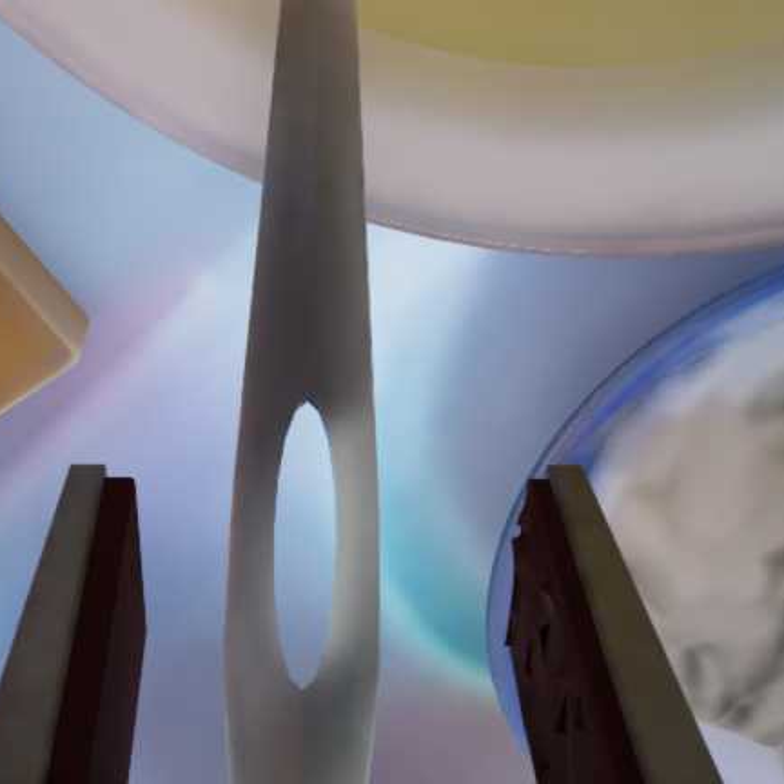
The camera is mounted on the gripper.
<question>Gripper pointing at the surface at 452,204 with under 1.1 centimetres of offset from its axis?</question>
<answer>no</answer>
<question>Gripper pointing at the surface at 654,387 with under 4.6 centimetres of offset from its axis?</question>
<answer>no</answer>
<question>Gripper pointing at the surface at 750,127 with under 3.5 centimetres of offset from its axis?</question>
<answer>no</answer>
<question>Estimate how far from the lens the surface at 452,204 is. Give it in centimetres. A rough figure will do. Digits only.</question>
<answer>16</answer>
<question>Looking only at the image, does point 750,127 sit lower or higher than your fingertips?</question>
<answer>higher</answer>
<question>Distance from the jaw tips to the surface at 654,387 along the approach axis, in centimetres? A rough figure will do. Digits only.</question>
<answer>14</answer>
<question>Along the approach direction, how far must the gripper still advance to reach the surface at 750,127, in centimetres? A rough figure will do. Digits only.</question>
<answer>6</answer>
